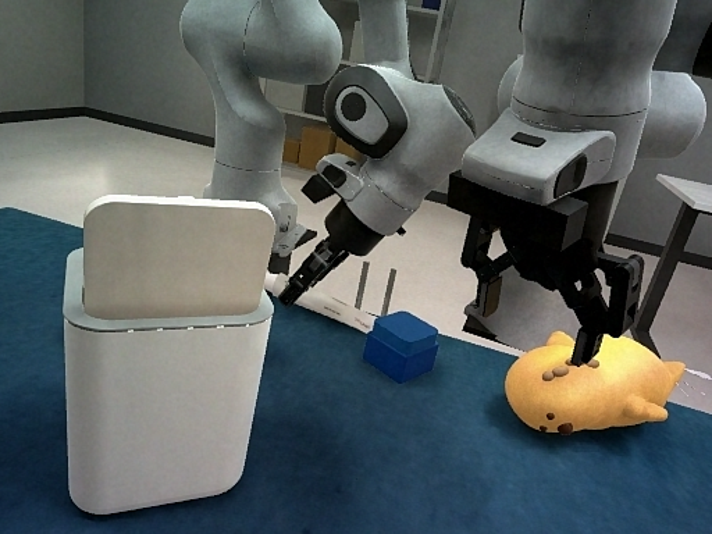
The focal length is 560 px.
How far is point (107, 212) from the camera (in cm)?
32.0
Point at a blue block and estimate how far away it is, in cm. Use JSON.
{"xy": [394, 338], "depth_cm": 64.7}
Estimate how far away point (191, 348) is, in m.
0.374
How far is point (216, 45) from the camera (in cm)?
82.0
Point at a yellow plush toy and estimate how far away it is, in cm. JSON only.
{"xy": [545, 381], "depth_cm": 57.1}
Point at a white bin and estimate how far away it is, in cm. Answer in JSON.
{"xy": [136, 420], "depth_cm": 38.2}
